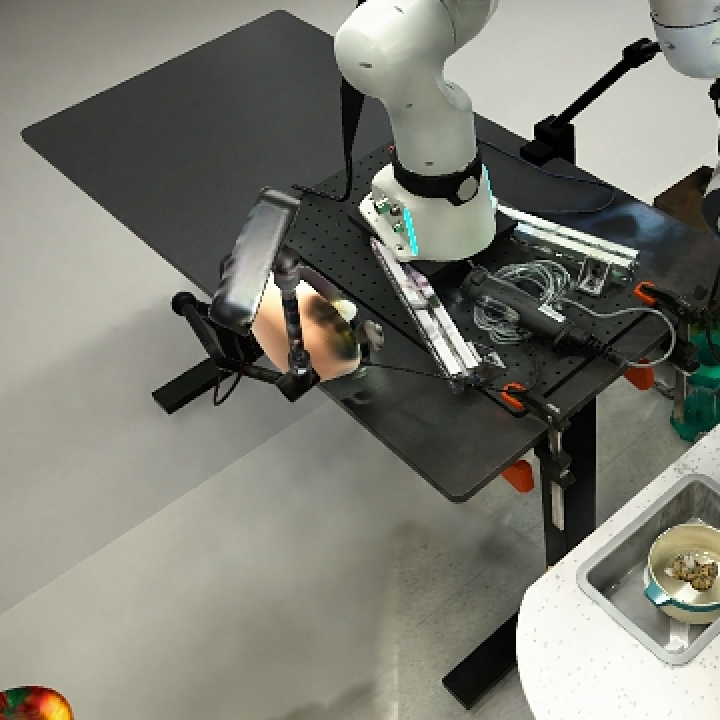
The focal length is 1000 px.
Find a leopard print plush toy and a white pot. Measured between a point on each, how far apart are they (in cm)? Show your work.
Leopard print plush toy: at (679, 569), depth ≈ 133.5 cm
White pot: at (685, 603), depth ≈ 126.6 cm
Difference in the image plane ≈ 2.9 cm
Depth difference = 133.5 - 126.6 = 6.9 cm
Straight-line distance = √(difference in the image plane² + depth difference²) = √(2.9² + 6.9²) = 7.5 cm
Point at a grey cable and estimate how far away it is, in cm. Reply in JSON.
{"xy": [545, 275], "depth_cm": 143.8}
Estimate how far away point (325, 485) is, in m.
2.130
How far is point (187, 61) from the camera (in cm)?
200.1
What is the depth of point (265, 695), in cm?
181.4
